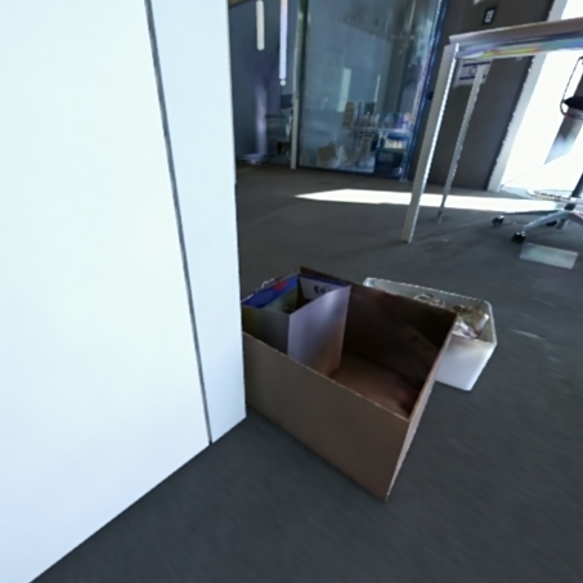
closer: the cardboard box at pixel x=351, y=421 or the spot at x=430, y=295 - The cardboard box at pixel x=351, y=421
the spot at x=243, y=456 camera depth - 64.8 centimeters
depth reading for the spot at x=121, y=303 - 40.3 centimeters
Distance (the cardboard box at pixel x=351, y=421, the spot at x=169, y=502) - 38.7 centimeters
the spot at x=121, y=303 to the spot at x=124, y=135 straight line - 21.1 centimeters
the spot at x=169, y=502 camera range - 55.0 centimeters
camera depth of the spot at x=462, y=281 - 153.0 centimeters
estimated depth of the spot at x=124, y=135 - 34.4 centimeters
